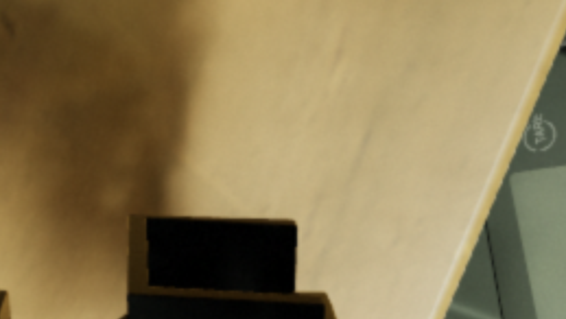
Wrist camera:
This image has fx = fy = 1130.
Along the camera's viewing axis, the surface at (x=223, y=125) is 25 centimetres out.
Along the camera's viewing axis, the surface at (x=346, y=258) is 26 centimetres out.
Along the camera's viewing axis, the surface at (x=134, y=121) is 25 centimetres out.
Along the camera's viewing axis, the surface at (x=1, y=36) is 24 centimetres out.
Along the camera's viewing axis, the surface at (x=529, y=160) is 37 centimetres out.
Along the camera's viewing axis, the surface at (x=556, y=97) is 37 centimetres out.
